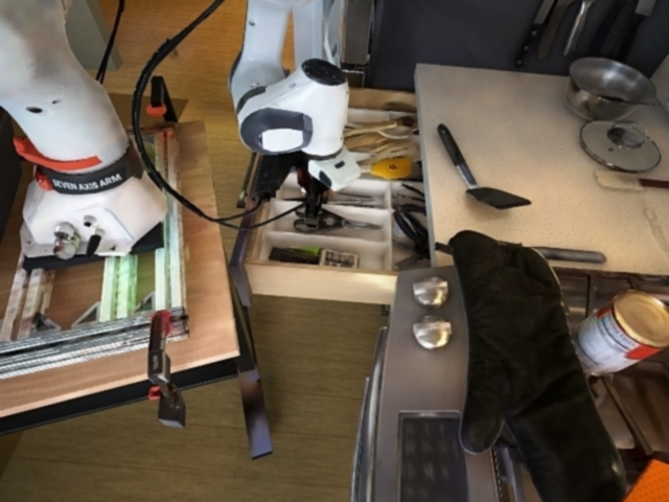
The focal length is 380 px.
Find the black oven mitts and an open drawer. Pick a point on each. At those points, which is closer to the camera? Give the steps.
Black oven mitts: at (547, 401), depth ~ 45.9 cm
Open drawer: at (321, 279), depth ~ 76.0 cm
Compare the depths: 45.9 < 76.0
Answer: black oven mitts
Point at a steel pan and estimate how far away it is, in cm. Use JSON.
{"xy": [609, 83], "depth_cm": 97.9}
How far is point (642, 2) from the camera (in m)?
0.88
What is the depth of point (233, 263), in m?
0.70
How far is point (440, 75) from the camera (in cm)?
101.5
